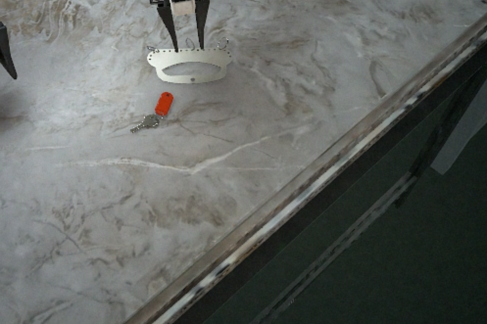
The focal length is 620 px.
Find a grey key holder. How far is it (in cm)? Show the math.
Pixel: (171, 58)
Opposite edges: (155, 69), (232, 57)
Size in pixels = sqrt((232 - 155)^2 + (69 - 57)^2) = 78 px
Actual size ≈ 13.9 cm
Depth = focal length * actual size / size in pixels = 620 * 13.9 / 78 = 110.5 cm
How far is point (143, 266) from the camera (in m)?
0.855
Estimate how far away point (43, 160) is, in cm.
95.5
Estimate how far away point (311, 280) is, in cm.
148.9
